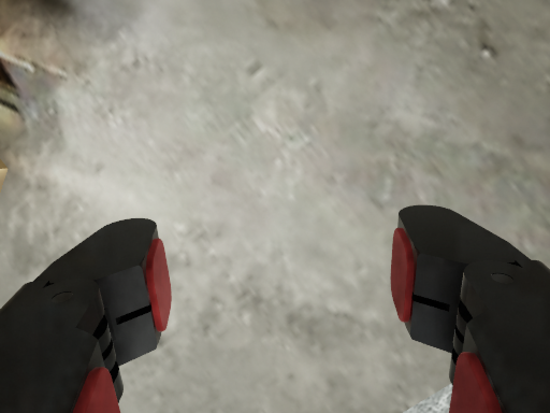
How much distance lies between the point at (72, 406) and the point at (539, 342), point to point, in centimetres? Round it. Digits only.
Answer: 11
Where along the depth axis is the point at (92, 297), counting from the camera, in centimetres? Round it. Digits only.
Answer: 12
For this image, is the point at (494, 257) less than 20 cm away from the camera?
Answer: yes
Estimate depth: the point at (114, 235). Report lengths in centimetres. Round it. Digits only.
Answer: 17
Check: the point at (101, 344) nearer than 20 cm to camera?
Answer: yes
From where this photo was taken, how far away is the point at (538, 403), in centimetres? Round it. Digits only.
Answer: 8
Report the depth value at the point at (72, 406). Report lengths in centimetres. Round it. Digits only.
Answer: 9
